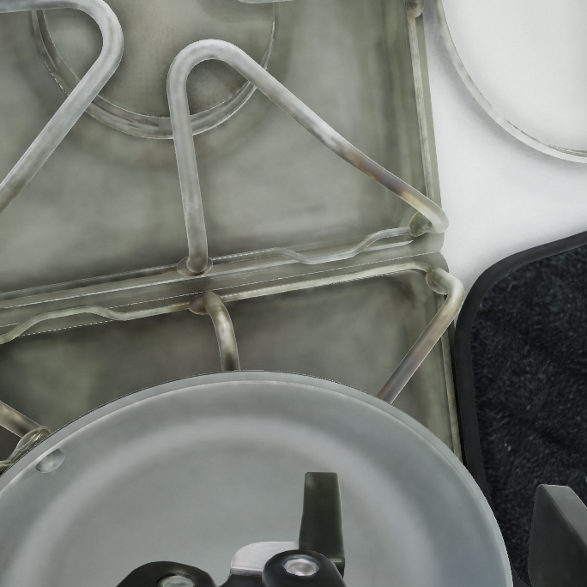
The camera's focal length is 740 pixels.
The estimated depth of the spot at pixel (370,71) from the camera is 339 millimetres.
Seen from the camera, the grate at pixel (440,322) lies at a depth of 303 millimetres.
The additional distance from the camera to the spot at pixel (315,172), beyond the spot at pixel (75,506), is 66 millimetres.
